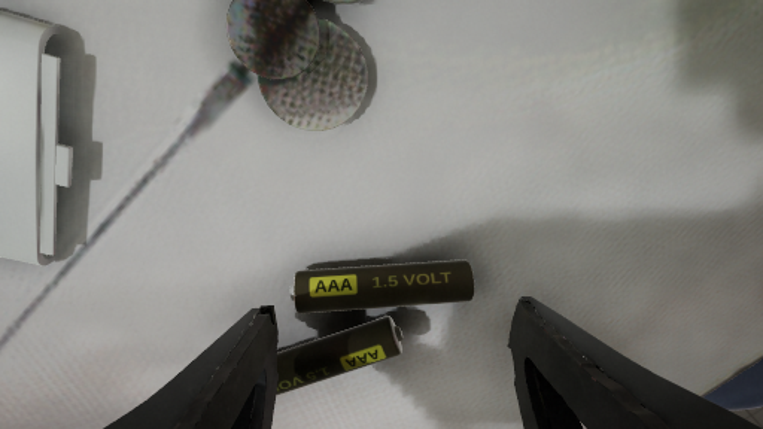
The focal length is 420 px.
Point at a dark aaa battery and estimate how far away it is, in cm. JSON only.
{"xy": [406, 282], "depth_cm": 9.9}
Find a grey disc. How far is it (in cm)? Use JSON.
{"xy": [268, 36], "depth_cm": 8.1}
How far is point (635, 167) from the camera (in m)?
0.102
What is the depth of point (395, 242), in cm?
10.5
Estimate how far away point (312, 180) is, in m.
0.098
